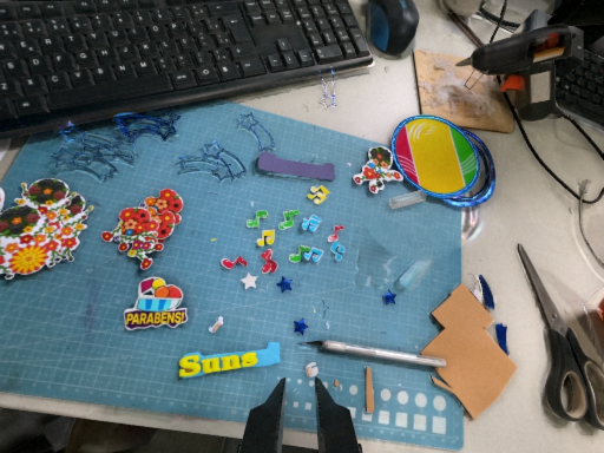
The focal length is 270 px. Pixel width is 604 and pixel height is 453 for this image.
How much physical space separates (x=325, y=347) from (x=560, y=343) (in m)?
0.256

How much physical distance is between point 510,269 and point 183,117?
400mm

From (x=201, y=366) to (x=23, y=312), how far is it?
14.6 cm

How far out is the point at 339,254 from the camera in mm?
272

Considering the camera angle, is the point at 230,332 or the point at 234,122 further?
the point at 234,122

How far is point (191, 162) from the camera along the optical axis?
273mm

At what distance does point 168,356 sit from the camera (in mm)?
224

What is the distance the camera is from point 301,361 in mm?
242

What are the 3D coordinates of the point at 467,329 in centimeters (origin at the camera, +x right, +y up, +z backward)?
(16.8, -10.4, -27.3)

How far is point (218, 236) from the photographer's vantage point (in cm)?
25.8

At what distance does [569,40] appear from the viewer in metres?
0.295

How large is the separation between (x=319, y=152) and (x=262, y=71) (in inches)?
4.33

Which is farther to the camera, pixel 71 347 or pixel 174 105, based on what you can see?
pixel 174 105

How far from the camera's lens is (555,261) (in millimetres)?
325

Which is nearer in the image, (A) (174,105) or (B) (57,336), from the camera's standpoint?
(B) (57,336)

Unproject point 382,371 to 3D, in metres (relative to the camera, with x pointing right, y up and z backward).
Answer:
(0.075, -0.135, -0.252)

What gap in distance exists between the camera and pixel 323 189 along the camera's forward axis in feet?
0.947
